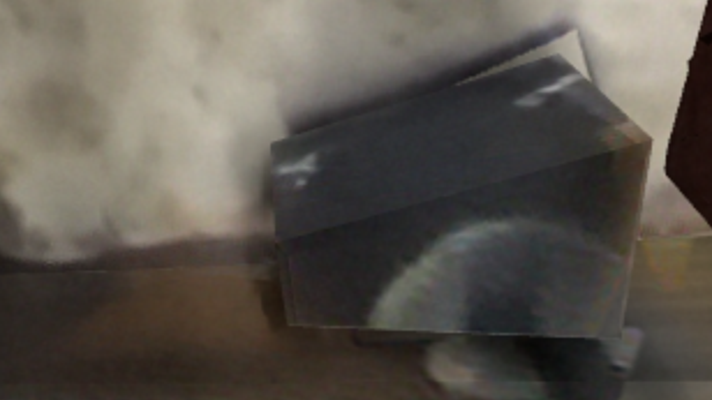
Q1. Would you mind estimating how wide the small dark box is?
A1. 5.2 cm.

Q2. What's the depth to the small dark box?
A2. 9.8 cm.

